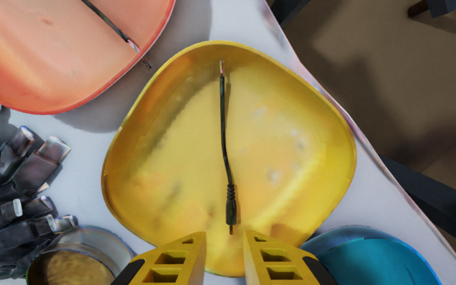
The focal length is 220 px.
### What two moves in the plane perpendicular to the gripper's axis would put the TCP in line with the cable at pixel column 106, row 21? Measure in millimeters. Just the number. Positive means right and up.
-73, 110

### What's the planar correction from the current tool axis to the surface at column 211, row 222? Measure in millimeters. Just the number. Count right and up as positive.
-12, -36

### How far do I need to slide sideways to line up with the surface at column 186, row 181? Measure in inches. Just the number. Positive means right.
-1.2

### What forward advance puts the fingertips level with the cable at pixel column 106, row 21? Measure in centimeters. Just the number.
6.6

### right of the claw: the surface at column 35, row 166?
No.

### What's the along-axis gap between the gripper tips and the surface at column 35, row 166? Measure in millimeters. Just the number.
53

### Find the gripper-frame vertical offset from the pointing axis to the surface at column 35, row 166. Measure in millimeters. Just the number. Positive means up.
16

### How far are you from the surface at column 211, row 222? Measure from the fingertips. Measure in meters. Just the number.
0.065

